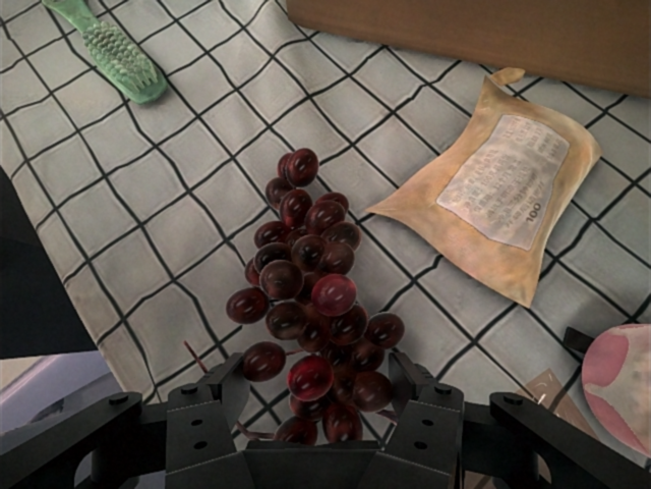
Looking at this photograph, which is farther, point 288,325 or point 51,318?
point 51,318

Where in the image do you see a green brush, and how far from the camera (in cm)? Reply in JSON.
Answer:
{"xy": [138, 78], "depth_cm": 20.6}

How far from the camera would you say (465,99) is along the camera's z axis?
0.213m

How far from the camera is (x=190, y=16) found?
24.4 cm

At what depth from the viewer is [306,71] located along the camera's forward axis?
0.702ft

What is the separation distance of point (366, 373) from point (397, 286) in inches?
2.39

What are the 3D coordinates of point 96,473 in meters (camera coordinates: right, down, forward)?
(-0.062, 0.062, 0.079)

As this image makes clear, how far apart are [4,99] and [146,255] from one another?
0.604 ft

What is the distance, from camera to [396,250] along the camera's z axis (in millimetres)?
180

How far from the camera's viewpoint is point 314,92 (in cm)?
21.1

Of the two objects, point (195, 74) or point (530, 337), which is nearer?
point (530, 337)

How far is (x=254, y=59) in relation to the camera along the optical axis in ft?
0.741

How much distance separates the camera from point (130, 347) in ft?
0.562

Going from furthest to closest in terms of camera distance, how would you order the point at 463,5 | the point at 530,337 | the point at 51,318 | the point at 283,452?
the point at 51,318, the point at 463,5, the point at 530,337, the point at 283,452

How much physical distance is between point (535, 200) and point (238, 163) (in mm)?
180

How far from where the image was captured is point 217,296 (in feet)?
0.583

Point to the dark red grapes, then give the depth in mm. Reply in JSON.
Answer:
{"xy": [321, 242], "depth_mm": 125}

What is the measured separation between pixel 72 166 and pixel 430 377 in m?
0.263

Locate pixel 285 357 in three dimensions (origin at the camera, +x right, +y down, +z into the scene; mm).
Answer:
(-18, 50, 129)
